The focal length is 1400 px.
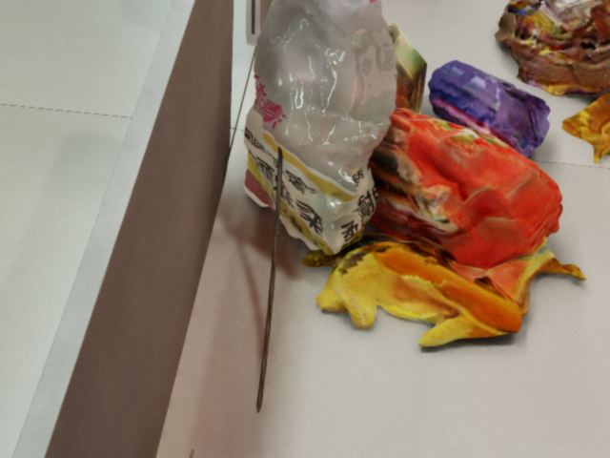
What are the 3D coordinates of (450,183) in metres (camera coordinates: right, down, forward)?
(0.132, -0.041, 1.269)

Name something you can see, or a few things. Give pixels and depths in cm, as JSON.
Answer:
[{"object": "yellow-orange trash", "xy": [416, 274], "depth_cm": 130.6}]

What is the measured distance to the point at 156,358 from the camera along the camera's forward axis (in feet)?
3.52

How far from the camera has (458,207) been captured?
1.28m

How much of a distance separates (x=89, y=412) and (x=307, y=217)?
1.735ft

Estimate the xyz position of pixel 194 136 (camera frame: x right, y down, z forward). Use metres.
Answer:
(-0.090, -0.075, 1.150)

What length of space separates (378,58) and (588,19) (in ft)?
1.24

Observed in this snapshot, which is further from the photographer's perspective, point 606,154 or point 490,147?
point 606,154

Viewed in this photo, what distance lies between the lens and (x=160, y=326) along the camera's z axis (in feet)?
3.53

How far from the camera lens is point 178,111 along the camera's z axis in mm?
1044

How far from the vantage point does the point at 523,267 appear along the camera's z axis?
131.8 cm

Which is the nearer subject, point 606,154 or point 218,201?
point 218,201

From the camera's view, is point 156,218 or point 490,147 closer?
point 156,218

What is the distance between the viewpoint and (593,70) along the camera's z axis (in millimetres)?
1558

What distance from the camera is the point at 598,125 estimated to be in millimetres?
1525

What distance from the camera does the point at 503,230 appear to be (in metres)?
1.31

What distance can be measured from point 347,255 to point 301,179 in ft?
0.28

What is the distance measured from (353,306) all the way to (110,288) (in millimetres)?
463
